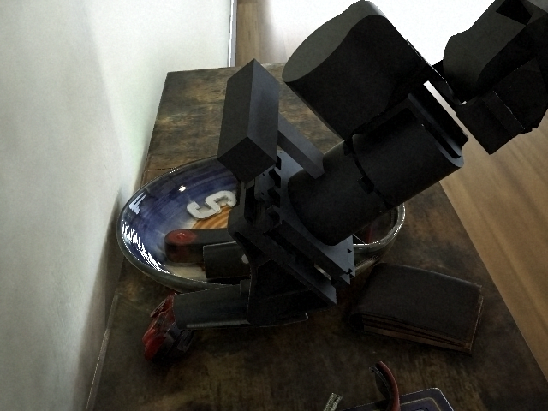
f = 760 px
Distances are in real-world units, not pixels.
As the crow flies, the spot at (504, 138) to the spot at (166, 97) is 80 cm.
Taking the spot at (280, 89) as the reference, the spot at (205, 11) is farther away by 113 cm.
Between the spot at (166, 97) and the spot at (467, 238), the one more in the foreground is the spot at (467, 238).
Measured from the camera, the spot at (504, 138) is 45 cm away.
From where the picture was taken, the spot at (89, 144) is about 68 cm away.
